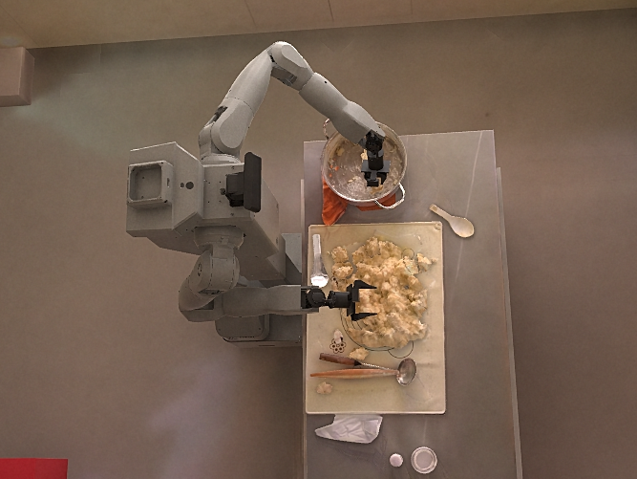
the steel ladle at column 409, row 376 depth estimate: 10ft.
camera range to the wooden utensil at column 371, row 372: 10ft.
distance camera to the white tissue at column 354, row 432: 10ft.
